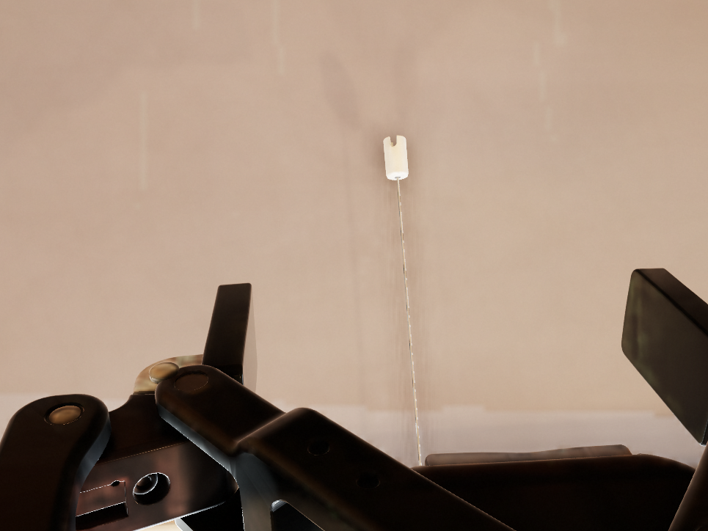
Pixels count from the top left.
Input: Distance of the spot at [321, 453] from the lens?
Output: ~9.5 centimetres
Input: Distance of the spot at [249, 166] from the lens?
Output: ~42.1 centimetres
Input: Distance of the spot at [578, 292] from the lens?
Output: ~41.8 centimetres
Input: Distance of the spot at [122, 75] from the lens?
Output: ~42.8 centimetres
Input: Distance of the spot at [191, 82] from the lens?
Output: ~43.0 centimetres
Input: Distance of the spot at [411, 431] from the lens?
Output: ~39.4 centimetres
